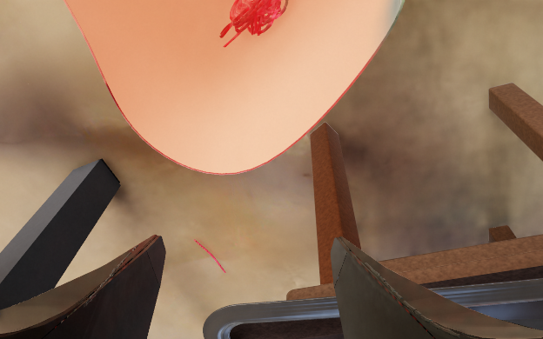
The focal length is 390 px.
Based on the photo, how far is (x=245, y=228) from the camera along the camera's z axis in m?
0.651

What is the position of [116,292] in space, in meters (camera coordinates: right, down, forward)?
(-0.040, 0.031, 0.100)

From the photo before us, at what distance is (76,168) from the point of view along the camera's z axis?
60.6 centimetres

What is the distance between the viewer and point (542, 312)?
0.201 m

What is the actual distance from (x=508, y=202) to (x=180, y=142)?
0.541 metres

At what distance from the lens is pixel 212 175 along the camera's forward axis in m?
0.596

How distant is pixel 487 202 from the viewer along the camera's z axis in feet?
1.934

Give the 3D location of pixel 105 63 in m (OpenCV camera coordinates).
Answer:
(-0.092, -0.058, 0.216)

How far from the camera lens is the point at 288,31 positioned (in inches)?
12.17

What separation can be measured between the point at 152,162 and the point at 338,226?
0.342m

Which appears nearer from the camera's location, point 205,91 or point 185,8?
point 205,91

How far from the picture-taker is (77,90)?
0.535 metres

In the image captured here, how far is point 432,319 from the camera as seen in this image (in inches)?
2.89

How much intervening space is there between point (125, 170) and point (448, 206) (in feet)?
1.640

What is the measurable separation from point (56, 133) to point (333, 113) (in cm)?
40.2

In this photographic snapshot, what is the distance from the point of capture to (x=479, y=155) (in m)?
0.547

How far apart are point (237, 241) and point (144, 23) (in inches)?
17.79

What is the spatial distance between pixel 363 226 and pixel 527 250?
345mm

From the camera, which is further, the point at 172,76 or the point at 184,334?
the point at 184,334

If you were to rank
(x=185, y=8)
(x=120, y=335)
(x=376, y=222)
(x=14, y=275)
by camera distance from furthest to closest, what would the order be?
1. (x=376, y=222)
2. (x=14, y=275)
3. (x=185, y=8)
4. (x=120, y=335)

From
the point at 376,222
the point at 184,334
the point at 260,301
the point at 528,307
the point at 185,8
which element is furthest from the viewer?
the point at 184,334

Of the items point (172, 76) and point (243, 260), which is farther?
point (243, 260)

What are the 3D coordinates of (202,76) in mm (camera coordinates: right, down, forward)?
(-54, -73, 307)
